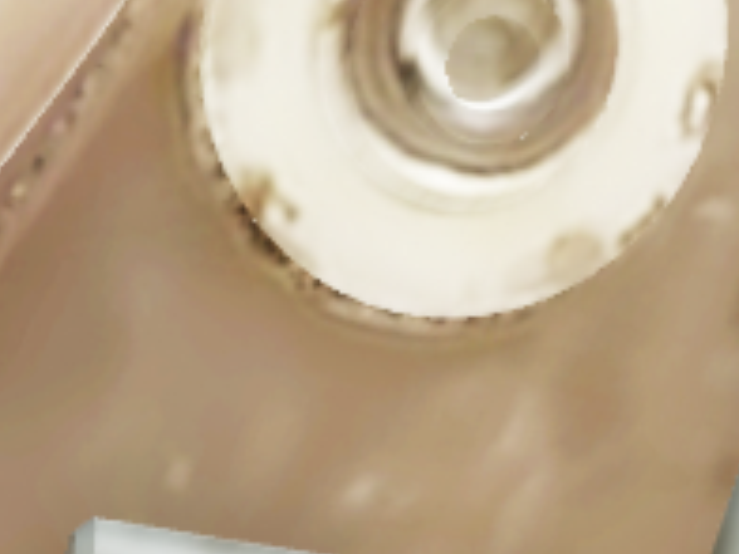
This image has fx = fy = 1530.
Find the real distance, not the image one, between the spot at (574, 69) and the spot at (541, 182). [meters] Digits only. 0.014
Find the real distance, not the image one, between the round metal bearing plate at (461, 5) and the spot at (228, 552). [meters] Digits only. 0.070
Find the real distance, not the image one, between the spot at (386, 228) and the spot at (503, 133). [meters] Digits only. 0.018
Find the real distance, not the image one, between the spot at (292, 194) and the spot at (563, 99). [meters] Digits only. 0.033
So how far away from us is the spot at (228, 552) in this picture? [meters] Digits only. 0.183
